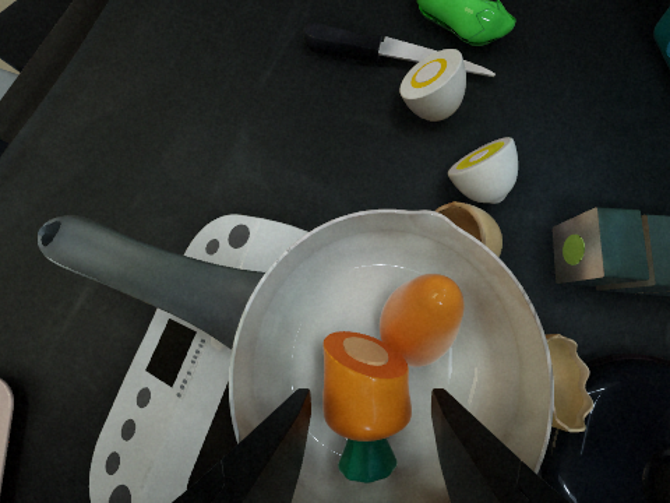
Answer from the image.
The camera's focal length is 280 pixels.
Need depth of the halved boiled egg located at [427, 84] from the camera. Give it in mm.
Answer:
Maybe 159 millimeters.
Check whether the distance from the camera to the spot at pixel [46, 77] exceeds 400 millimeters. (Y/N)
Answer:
N.
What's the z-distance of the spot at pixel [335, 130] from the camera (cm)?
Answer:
Approximately 19.6 centimeters.
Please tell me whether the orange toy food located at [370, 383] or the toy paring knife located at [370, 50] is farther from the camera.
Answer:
That would be the toy paring knife.
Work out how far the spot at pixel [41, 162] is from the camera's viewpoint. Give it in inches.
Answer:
That's 8.6 inches.
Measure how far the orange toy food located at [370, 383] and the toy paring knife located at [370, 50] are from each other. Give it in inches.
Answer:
Straight line: 8.1 inches.
